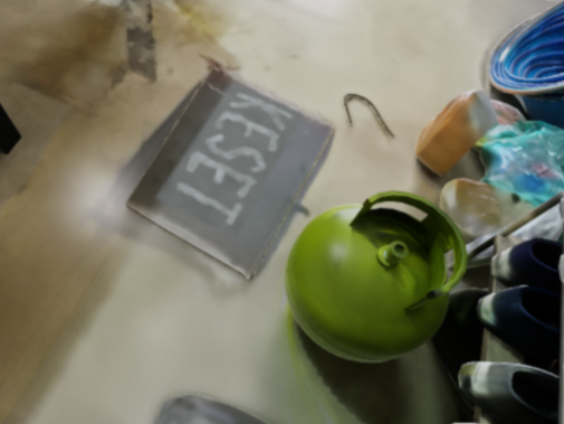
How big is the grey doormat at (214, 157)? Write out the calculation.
Real size ≈ 33.0 cm
Edge pixels: (171, 131), (290, 204)
Size in the image = √((290 − 171)² + (204 − 131)²) = 140 px
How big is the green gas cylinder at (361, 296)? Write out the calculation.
Real size ≈ 29.5 cm
Edge pixels: (336, 355), (407, 192)
Size in the image = √((407 − 336)² + (355 − 192)²) = 178 px
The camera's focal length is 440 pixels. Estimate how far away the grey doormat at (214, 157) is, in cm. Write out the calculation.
Depth = focal length × real size ÷ size in the image = 440 × 33.0 ÷ 140 = 103.7 cm
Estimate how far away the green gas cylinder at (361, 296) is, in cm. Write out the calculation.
Depth = focal length × real size ÷ size in the image = 440 × 29.5 ÷ 178 = 72.9 cm
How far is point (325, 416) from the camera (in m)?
0.792
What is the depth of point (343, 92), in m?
1.177
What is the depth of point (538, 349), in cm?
66.0
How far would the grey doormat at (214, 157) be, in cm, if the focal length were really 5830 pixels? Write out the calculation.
Depth = focal length × real size ÷ size in the image = 5830 × 33.0 ÷ 140 = 1374.2 cm
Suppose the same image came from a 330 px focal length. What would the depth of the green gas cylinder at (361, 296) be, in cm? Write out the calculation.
Depth = focal length × real size ÷ size in the image = 330 × 29.5 ÷ 178 = 54.7 cm
